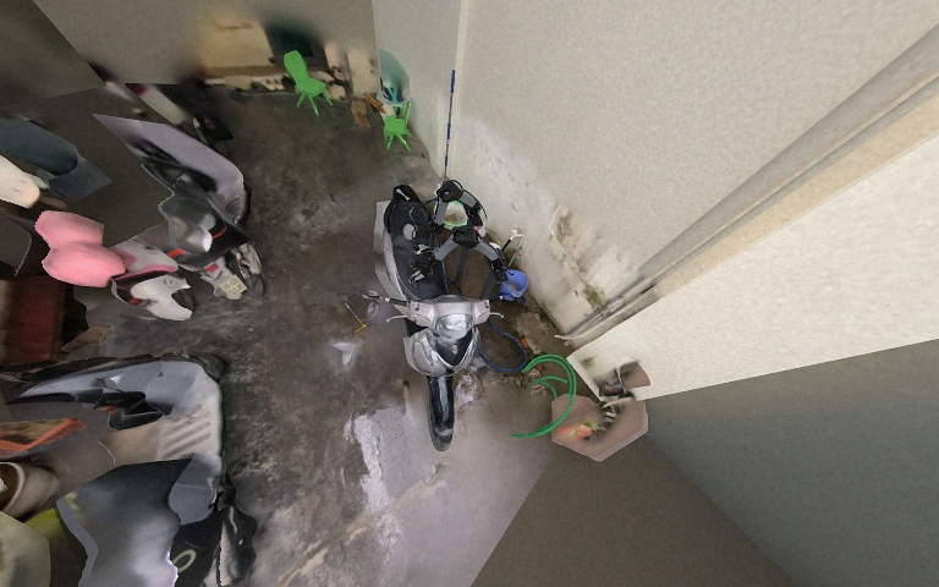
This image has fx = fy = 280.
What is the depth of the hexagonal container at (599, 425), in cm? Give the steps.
Actual size ≈ 39.9 cm
Endpoints: (599, 402), (600, 460)
Size in pixels = sqrt((600 - 599)^2 + (460 - 402)^2) = 58 px
Distance = focal length * actual size / size in pixels = 280 * 39.9 / 58 = 192.6 cm
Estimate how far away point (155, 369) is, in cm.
145.6
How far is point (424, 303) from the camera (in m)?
1.454
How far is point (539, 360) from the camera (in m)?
2.485
